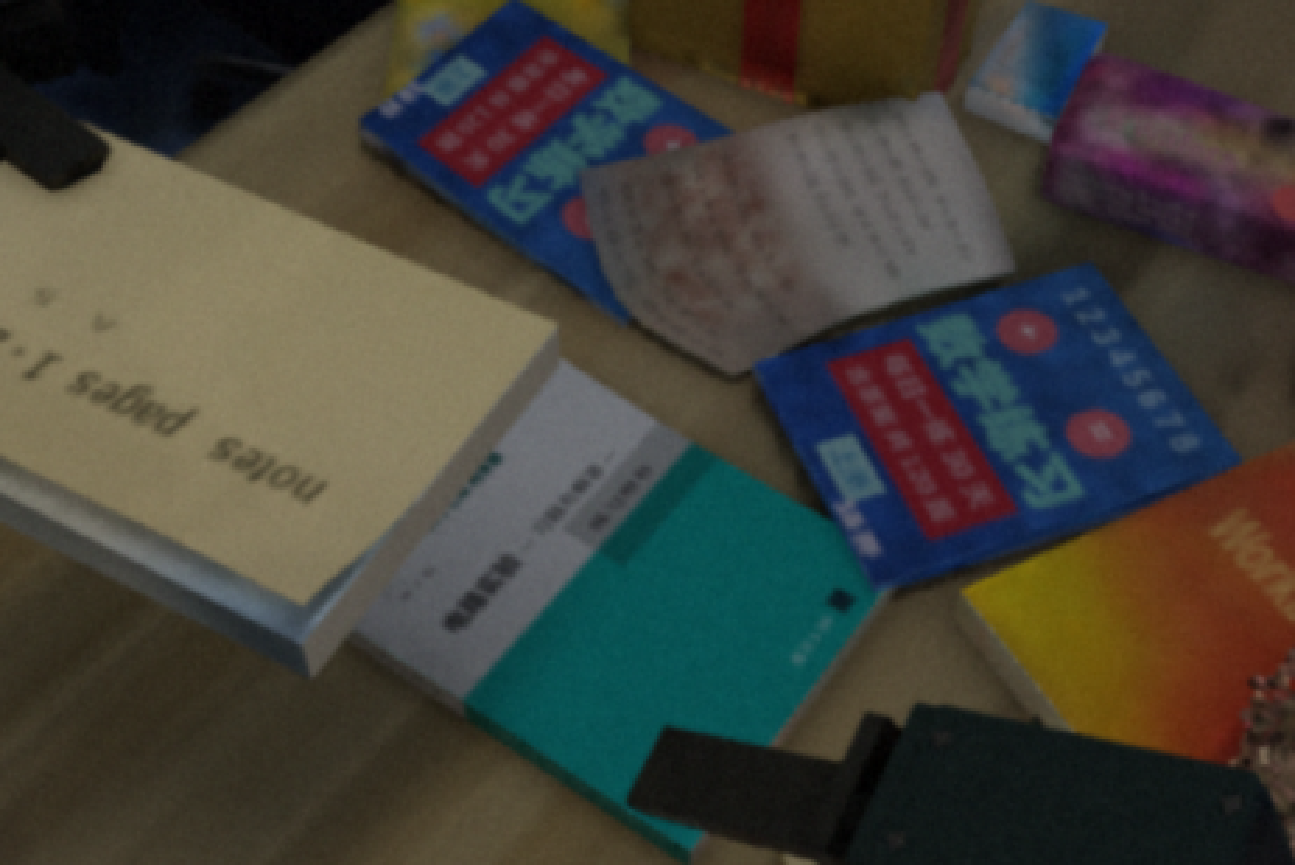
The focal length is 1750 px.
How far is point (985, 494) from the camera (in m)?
0.893
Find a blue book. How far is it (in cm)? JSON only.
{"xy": [991, 463], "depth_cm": 90.6}
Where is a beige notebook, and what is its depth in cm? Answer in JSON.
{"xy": [149, 351], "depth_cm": 53.0}
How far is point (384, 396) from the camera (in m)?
0.523
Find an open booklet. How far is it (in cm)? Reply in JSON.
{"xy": [792, 258], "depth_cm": 100.3}
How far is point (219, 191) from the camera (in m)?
0.575
